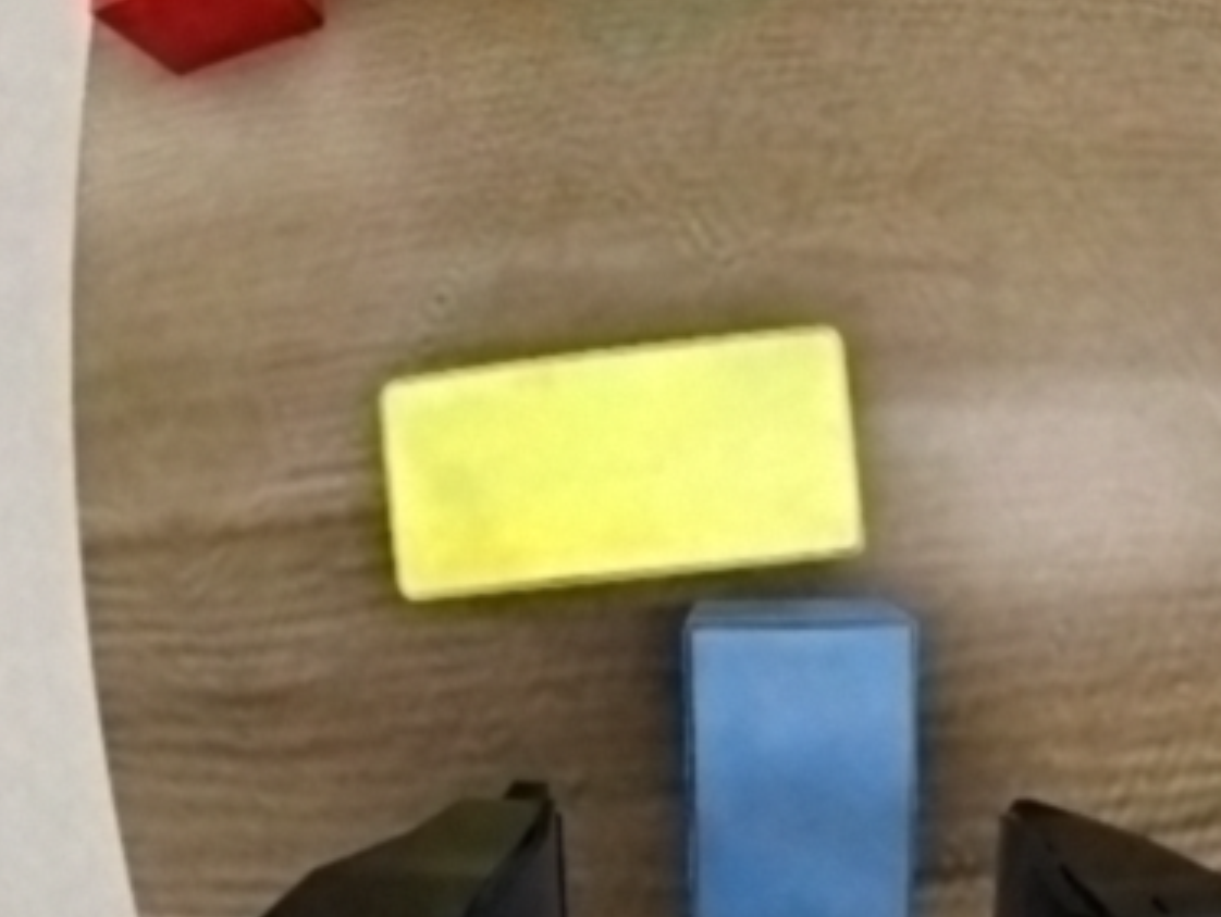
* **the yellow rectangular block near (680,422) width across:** 1.1 inches
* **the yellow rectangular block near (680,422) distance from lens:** 5.0 inches
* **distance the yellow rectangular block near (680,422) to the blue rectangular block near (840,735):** 1.7 inches
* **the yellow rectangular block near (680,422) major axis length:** 2.4 inches
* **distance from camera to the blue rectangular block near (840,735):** 5.0 inches
